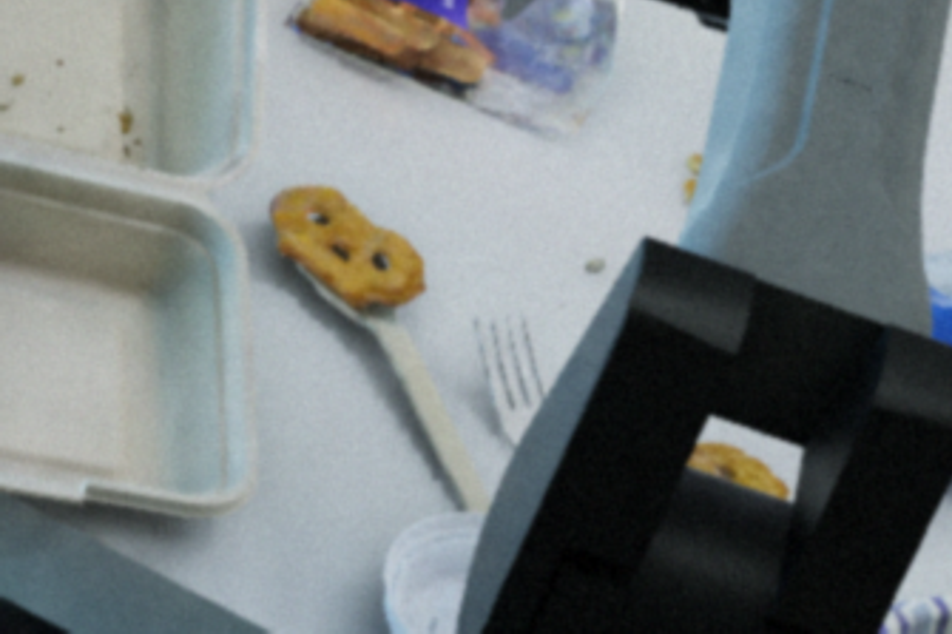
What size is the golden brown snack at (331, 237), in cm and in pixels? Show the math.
True size ~ 6.1 cm
Opposite edges: (275, 195), (412, 298)
Size in the image = sqrt((412 - 275)**2 + (298 - 195)**2) = 171 px
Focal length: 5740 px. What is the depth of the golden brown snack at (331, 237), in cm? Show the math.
Distance from the camera = focal length * true size / size in the image = 5740 * 6.1 / 171 = 204.8 cm
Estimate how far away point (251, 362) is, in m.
1.88
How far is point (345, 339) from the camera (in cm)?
196.1
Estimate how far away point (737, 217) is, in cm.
138.6
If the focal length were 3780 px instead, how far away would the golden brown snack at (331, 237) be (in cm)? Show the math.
Distance from the camera = focal length * true size / size in the image = 3780 * 6.1 / 171 = 134.8 cm
